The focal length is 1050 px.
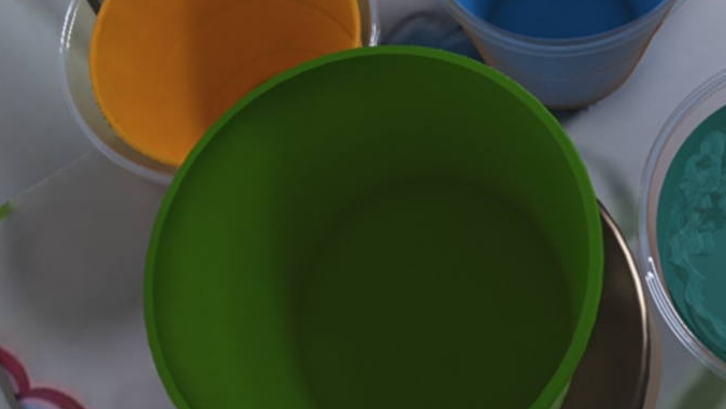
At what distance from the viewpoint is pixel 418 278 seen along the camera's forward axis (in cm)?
17.0

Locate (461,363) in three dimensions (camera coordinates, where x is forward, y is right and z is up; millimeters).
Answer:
(165, 16, -25)

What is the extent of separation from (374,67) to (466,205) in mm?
44

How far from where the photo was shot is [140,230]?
340 mm

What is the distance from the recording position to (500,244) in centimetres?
16.9

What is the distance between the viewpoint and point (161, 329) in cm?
13.0

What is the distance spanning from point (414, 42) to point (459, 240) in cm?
17.9

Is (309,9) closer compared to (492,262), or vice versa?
(492,262)

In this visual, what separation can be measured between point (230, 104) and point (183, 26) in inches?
1.72

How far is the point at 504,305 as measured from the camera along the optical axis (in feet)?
0.546

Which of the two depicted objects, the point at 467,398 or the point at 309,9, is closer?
the point at 467,398

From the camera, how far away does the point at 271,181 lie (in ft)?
0.497

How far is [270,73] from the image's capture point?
344 mm

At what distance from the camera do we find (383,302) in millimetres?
170

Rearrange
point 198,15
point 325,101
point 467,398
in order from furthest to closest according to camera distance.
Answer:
1. point 198,15
2. point 467,398
3. point 325,101

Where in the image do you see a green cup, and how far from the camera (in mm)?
(398,255), 172 mm

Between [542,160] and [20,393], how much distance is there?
24.2cm

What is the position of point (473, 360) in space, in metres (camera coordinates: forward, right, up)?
(0.165, 0.017, -0.024)
